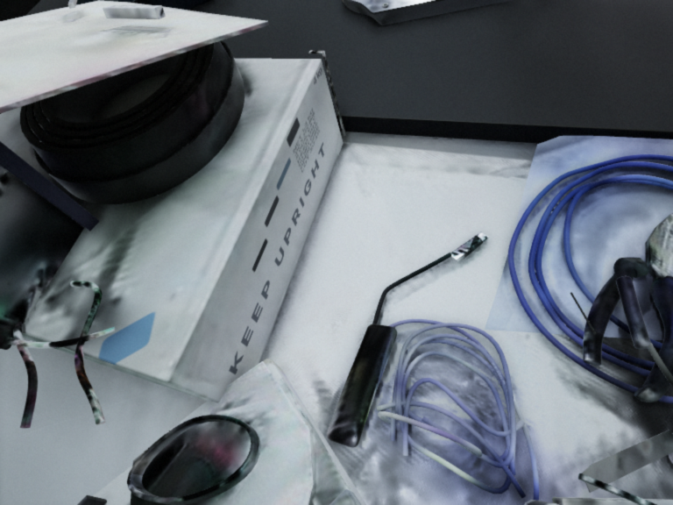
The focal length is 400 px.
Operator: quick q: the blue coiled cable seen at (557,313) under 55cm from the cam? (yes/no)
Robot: yes
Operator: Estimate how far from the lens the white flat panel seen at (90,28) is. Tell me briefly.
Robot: Around 33.0cm.
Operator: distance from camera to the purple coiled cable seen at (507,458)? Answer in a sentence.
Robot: The depth is 27.8cm.
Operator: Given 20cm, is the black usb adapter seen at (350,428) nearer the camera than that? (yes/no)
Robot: no
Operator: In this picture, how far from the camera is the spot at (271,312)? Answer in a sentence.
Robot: It's about 37.0cm away.
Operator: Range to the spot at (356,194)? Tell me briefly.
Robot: Close to 44.3cm.
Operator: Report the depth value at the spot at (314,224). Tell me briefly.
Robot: Looks like 43.4cm.
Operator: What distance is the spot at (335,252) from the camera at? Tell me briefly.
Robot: Around 41.1cm.
